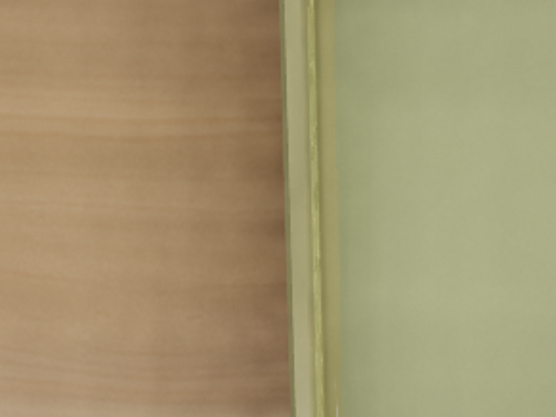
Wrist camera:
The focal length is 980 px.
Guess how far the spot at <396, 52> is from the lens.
252 mm.
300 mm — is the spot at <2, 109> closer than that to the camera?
Yep.
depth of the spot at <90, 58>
256 mm.
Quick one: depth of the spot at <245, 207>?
261 mm.
